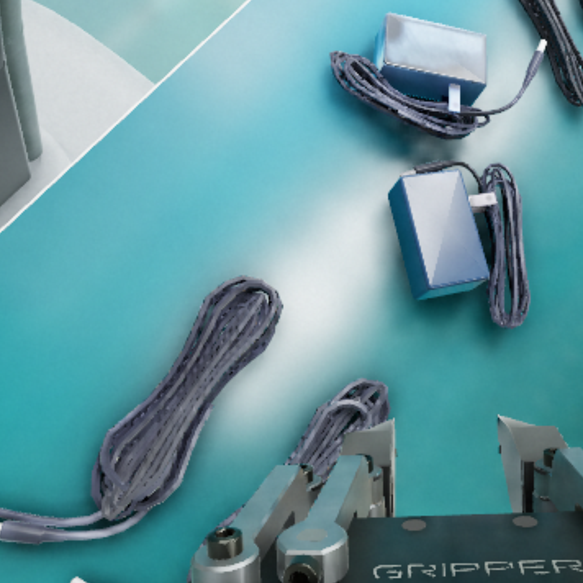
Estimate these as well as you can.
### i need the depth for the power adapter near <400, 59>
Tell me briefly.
Close to 359 mm.

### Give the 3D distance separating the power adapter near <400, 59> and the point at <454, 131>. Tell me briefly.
Looks like 45 mm.

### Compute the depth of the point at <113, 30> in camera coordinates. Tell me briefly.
I'd estimate 1176 mm.

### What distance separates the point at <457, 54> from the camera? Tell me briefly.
Around 366 mm.

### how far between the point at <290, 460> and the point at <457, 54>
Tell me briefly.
~216 mm

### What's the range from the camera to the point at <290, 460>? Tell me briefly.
That's 318 mm.

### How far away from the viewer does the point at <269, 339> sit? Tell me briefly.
The point at <269, 339> sits about 338 mm away.

